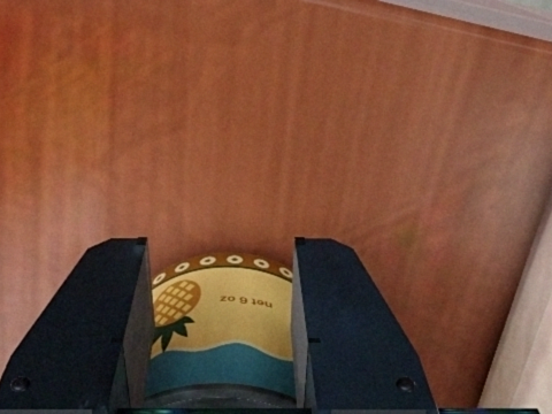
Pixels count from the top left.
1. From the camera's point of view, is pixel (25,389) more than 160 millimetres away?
nope
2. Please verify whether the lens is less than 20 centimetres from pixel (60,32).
yep
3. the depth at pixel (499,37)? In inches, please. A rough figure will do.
6 inches
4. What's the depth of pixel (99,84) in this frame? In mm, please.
156 millimetres
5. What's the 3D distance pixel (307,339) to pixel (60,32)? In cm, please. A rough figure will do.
10 centimetres
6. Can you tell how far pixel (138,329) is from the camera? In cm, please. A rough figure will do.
12 centimetres
